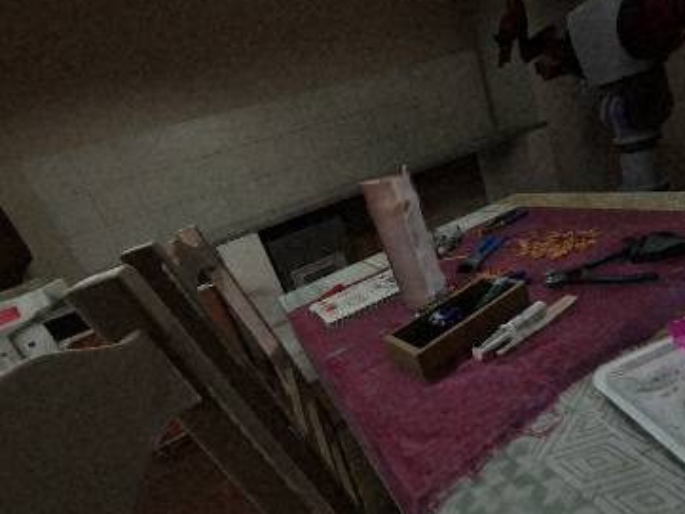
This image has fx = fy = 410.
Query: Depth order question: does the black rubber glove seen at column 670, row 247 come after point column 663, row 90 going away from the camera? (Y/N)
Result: N
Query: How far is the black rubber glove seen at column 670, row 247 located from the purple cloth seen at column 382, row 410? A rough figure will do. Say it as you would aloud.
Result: Fifty-two centimetres
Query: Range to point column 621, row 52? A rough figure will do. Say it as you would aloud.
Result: Ninety centimetres
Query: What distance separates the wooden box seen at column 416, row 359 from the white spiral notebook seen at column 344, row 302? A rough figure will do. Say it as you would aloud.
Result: Forty-one centimetres
